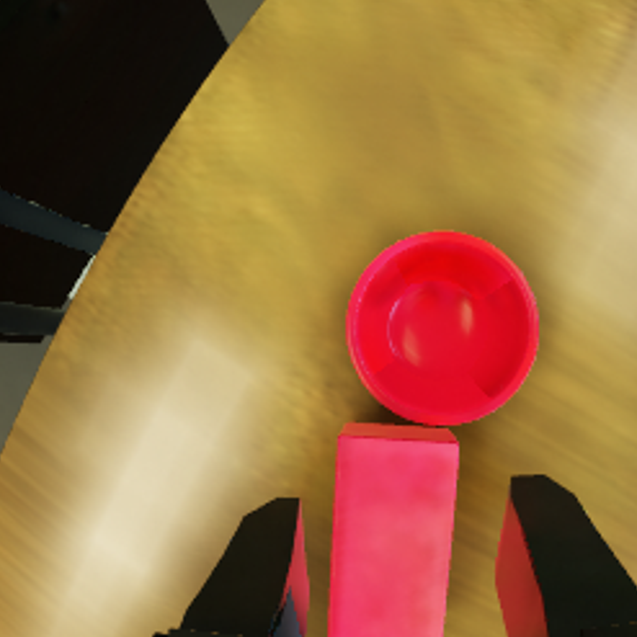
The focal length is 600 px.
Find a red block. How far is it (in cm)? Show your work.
Location: (382, 615)
Opposite edges: (332, 535), (450, 543)
Apparent size = sqrt((450 - 332)^2 + (543 - 535)^2) = 118 px
Real size: about 2.9 cm
Depth = focal length * real size / apparent size = 600 * 2.9 / 118 = 14.7 cm
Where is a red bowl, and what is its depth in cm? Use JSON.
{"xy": [424, 326], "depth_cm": 16.9}
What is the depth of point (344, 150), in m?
0.175
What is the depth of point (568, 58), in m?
0.179
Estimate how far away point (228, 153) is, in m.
0.175
